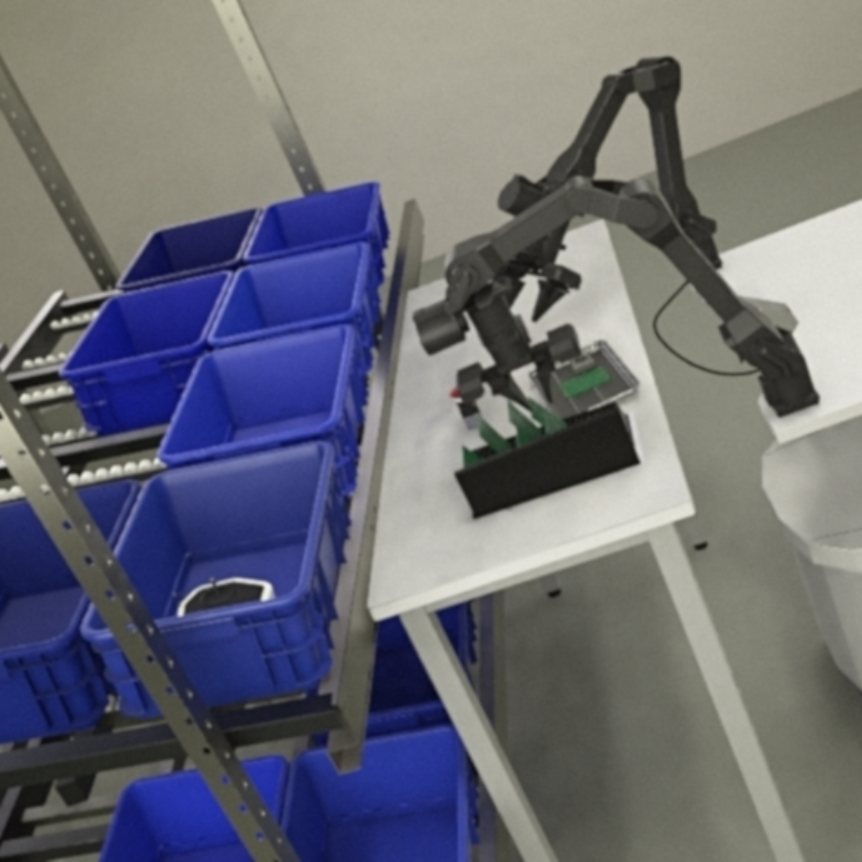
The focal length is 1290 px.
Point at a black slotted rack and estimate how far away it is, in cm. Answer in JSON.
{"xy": [583, 438], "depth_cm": 185.4}
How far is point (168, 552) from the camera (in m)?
1.952
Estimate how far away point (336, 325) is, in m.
2.443
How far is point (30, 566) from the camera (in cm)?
204.2
